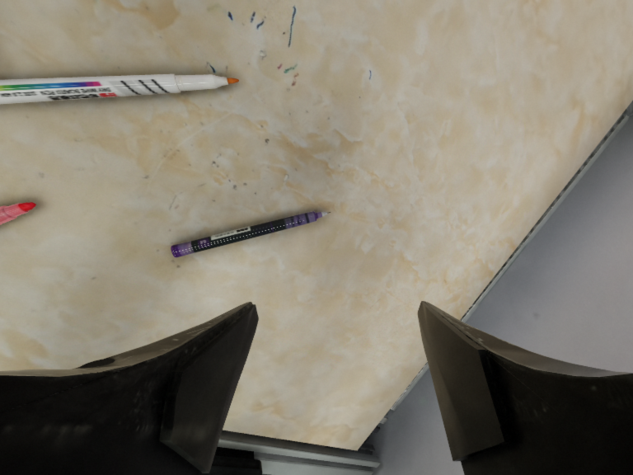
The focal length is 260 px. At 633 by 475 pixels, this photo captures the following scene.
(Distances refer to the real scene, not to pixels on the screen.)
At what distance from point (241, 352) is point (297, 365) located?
181mm

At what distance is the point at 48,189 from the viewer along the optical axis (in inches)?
7.39

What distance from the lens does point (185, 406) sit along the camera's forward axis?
0.291ft

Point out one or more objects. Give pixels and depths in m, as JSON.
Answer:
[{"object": "black pen", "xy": [236, 237], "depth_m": 0.215}]

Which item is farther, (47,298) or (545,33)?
(545,33)

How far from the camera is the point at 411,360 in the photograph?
34.0cm

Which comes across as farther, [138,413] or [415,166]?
[415,166]

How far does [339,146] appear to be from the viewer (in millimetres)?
221

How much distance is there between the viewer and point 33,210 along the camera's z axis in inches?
7.47

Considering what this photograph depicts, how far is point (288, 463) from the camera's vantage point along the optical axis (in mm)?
337

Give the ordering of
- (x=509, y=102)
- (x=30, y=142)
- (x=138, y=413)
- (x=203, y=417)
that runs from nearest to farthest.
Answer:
(x=138, y=413)
(x=203, y=417)
(x=30, y=142)
(x=509, y=102)

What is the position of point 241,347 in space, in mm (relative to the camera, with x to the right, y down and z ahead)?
(-32, 51, 128)

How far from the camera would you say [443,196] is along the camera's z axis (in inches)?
10.49

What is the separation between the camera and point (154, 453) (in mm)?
81

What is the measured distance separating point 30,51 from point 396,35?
9.04 inches

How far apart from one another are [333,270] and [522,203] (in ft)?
0.881

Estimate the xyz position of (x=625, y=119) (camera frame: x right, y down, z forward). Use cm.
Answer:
(48.2, -18.4, 32.8)

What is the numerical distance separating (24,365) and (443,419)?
280mm
